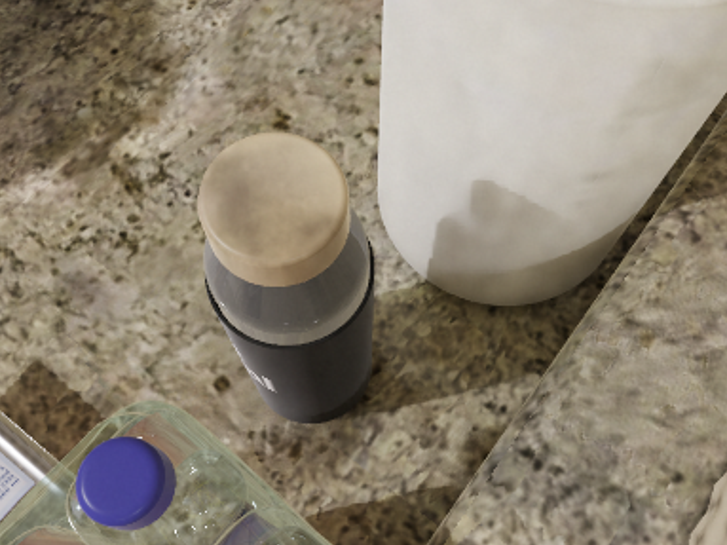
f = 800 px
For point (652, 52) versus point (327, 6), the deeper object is point (327, 6).
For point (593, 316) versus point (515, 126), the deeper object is point (593, 316).
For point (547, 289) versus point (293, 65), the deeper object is point (293, 65).
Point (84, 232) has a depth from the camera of 512 millimetres.
